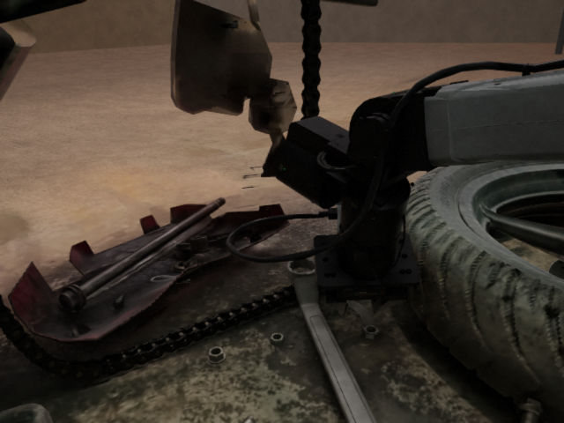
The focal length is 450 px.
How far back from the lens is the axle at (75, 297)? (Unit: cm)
~49.2 centimeters

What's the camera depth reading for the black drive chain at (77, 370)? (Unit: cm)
~43.2 centimeters

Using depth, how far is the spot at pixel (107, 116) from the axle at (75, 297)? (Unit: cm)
~145.6 centimeters

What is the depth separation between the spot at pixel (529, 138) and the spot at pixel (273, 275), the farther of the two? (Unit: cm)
~35.5 centimeters

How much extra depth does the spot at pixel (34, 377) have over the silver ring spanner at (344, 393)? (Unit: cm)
~6.8 centimeters

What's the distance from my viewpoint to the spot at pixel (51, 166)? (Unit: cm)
~116.3 centimeters

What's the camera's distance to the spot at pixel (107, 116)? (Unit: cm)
~178.6 centimeters

